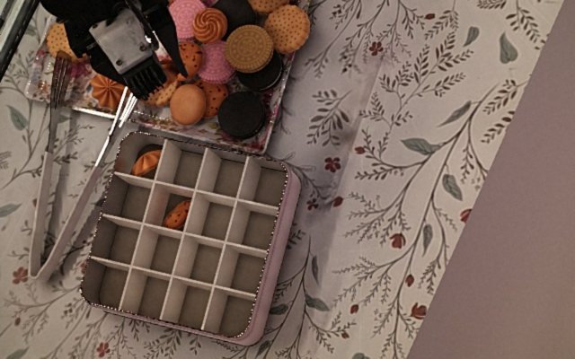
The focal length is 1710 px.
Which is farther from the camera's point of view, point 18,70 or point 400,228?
point 18,70

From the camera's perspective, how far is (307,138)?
5.727 ft

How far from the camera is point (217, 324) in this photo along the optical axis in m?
1.715

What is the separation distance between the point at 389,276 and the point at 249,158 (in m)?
0.183

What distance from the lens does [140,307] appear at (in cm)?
174.7

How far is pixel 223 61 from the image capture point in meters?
1.765

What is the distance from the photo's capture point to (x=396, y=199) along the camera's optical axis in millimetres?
1709

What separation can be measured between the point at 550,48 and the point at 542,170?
0.101 m

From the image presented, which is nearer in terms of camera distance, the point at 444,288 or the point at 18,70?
the point at 444,288

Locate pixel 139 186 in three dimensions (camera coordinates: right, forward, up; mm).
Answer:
(-154, 1776, -7)

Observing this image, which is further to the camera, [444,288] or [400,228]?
[400,228]

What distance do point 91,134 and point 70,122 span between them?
0.090 feet

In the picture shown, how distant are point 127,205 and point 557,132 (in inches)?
39.13

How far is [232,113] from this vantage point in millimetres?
1753

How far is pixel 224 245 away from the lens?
168.8 cm

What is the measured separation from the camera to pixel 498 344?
89.5 centimetres

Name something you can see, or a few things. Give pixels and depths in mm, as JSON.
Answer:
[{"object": "compartment box", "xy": [148, 280], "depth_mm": 1751}, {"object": "black round cookie", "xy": [250, 118], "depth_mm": 1747}, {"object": "orange swirl cookie", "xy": [212, 25], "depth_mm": 1769}, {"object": "tan round cookie", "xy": [186, 112], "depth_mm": 1761}]

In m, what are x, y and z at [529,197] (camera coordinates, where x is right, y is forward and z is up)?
(0.117, 0.825, -0.009)
